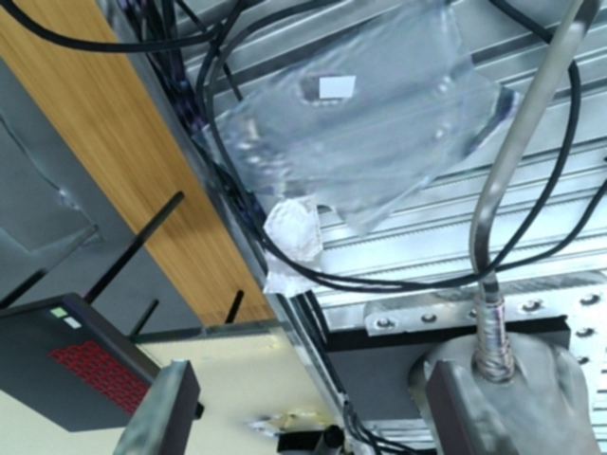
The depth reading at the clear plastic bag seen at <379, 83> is 20.9 cm.
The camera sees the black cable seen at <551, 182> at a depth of 19.7 cm.
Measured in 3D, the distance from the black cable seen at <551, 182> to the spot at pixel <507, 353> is 15.1 cm.
